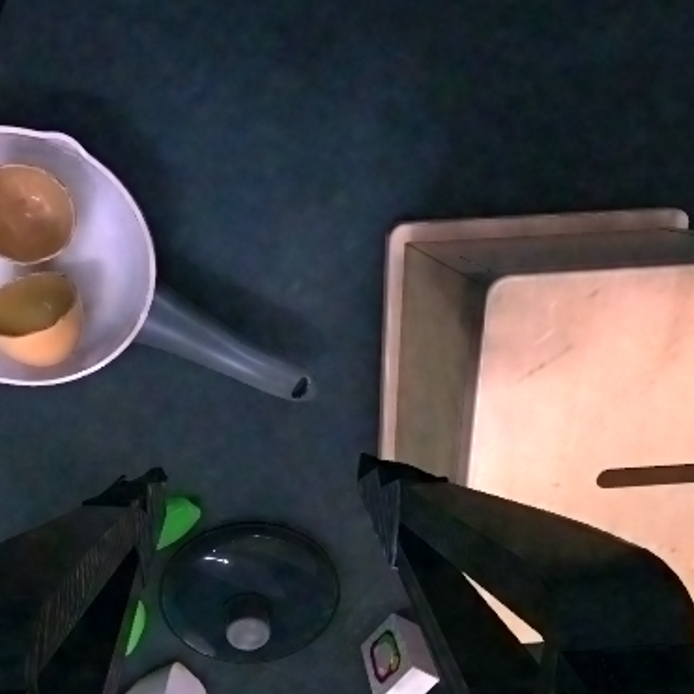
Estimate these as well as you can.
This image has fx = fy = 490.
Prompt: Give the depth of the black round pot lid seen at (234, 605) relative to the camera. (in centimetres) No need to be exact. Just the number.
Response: 30

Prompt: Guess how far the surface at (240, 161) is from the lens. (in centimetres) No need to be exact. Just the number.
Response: 22

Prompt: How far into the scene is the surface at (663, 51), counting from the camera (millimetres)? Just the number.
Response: 252

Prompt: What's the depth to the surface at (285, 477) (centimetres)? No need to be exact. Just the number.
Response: 30

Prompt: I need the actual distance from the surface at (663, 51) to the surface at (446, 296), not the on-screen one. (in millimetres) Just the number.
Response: 164

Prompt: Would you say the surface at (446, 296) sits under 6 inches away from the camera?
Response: nope

